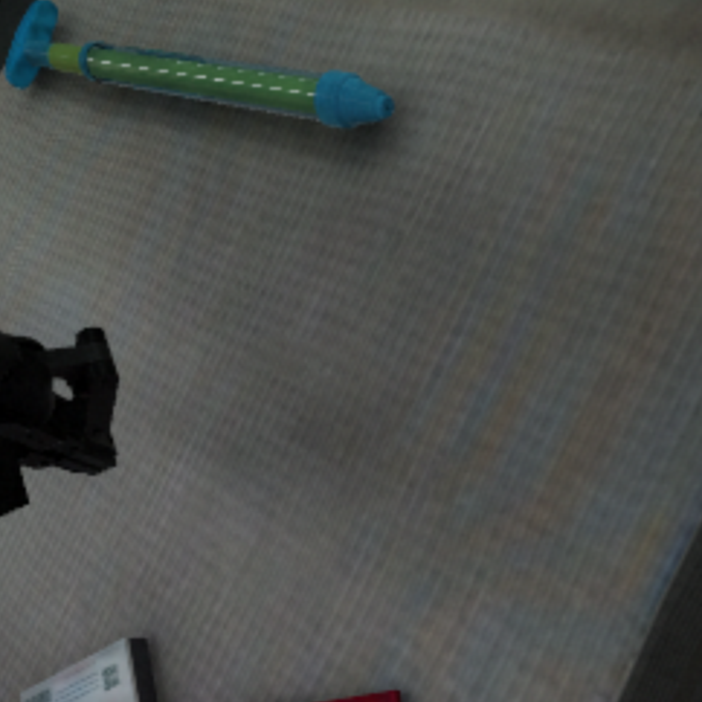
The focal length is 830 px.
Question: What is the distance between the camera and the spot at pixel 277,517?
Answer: 46.8 centimetres

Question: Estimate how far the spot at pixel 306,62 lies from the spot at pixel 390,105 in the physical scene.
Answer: 10.6 centimetres

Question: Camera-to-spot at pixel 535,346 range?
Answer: 41.4 centimetres

